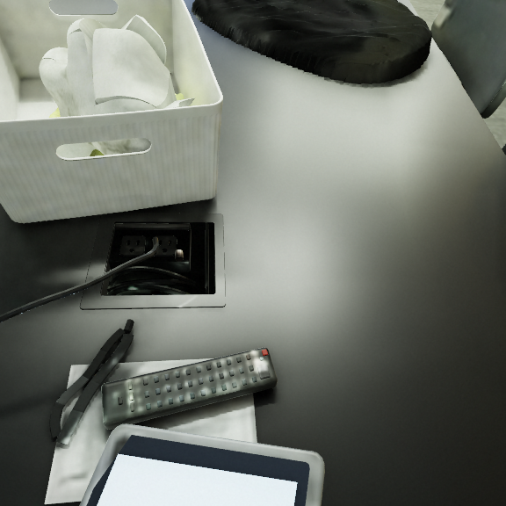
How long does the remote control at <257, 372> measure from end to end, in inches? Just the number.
7
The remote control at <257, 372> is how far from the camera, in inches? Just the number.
19
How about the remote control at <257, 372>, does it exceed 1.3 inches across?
Yes.
